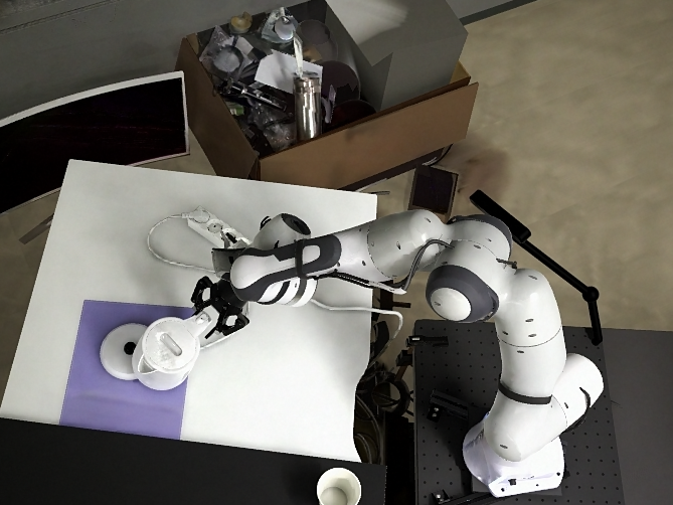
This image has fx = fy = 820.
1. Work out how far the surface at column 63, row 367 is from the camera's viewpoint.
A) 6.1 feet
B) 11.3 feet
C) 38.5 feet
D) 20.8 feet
A)
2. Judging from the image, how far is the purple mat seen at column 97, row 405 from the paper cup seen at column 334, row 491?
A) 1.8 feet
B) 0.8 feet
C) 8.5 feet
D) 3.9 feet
A)
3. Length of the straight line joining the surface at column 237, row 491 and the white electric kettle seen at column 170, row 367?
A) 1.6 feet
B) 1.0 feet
B)
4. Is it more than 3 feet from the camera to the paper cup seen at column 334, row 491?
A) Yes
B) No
A)
